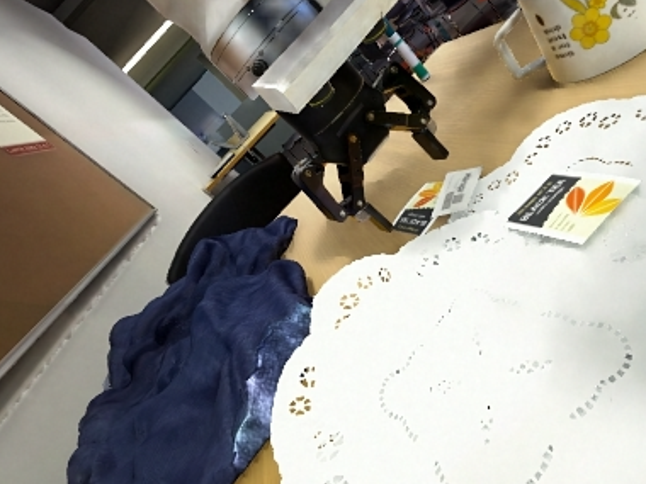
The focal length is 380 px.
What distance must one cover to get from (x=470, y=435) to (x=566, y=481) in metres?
0.044

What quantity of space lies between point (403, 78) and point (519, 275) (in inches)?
8.04

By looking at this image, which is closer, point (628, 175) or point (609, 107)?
point (628, 175)

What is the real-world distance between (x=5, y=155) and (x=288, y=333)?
1.207 meters

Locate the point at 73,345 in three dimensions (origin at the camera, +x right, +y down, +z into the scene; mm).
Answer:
(-499, 201, 791)

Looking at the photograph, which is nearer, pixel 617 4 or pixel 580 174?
pixel 580 174

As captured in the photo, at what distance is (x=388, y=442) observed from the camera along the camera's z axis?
0.701 ft

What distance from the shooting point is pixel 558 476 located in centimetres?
14.7

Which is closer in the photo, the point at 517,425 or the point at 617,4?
the point at 517,425

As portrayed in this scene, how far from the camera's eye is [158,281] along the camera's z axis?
4.068 feet

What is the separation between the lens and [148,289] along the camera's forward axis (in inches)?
45.54

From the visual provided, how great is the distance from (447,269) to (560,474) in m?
0.143

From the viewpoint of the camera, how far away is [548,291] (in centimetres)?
20.8

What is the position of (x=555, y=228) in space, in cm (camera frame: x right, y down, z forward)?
(13.9, -1.0, 22.6)

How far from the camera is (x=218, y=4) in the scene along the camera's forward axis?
0.255m

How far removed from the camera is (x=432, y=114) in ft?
1.692

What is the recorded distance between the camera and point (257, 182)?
1.109 m
